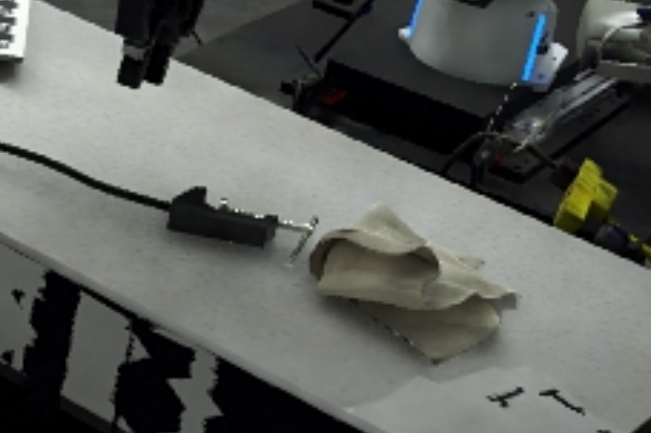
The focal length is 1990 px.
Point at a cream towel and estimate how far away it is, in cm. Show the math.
Location: (411, 273)
Endpoints: (327, 234), (490, 332)
Size in the image = √((490 − 327)² + (332 − 234)²) = 190 px
Actual size ≈ 15.9 cm
Depth = focal length × actual size / size in the image = 1990 × 15.9 / 190 = 166.5 cm
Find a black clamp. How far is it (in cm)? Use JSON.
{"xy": [219, 222], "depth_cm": 171.2}
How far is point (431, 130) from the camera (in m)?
2.17
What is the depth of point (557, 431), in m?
1.53
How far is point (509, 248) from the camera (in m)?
1.83
